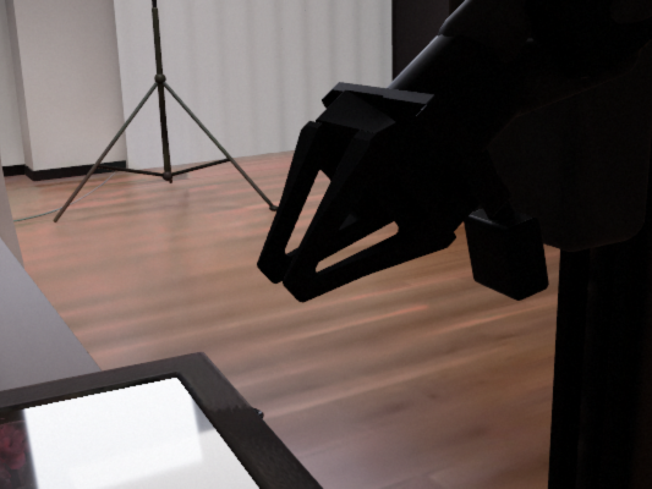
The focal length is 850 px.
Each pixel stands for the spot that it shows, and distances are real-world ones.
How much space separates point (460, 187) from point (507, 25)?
0.079 meters

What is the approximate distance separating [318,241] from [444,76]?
9.8 centimetres

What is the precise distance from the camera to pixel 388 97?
398 millimetres

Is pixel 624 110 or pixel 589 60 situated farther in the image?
pixel 624 110

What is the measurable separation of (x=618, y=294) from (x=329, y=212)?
475 millimetres

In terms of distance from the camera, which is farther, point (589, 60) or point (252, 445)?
point (589, 60)

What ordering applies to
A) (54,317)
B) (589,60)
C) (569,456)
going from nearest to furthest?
(589,60)
(54,317)
(569,456)

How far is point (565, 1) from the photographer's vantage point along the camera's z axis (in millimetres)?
386

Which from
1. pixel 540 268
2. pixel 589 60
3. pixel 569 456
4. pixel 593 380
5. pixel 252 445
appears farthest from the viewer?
pixel 569 456

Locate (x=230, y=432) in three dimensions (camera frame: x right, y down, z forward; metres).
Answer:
(-0.041, 0.081, 0.369)

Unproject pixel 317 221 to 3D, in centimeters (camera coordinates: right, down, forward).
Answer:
(-0.4, -1.0, 38.6)

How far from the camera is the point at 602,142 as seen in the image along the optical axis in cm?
64.8

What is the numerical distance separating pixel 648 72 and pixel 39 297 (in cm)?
57.4

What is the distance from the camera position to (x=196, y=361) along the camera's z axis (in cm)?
44.3

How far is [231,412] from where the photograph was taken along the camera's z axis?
38.7 centimetres

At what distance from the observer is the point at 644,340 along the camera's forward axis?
781mm

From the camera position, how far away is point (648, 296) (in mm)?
769

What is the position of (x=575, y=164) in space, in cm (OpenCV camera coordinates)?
(18.8, -6.0, 64.9)

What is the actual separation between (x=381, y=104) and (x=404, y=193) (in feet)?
0.144

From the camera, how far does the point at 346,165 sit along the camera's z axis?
1.257 feet

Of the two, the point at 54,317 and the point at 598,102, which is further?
the point at 54,317

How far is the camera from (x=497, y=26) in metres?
0.404

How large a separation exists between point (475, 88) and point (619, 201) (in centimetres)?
31.7
